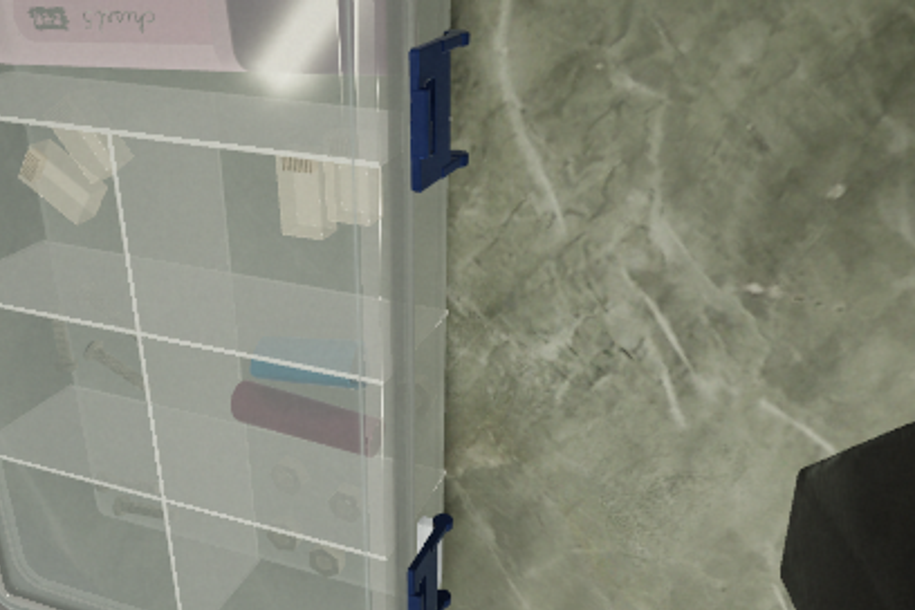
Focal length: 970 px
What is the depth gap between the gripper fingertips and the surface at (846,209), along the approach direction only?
The surface at (846,209) is 10.8 centimeters ahead.

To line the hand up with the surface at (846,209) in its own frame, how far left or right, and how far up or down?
Aligning the claw with the surface at (846,209) in the tool frame takes 9.0 centimeters to the right and 1.0 centimeters down.

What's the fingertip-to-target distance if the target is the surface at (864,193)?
It measures 14.2 centimeters.

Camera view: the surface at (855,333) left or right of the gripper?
Right, no doubt.

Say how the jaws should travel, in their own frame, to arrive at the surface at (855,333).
It's 9.6 centimeters to the right, 3.7 centimeters down and 10.6 centimeters forward in the gripper's frame.

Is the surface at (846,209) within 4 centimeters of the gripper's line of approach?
no

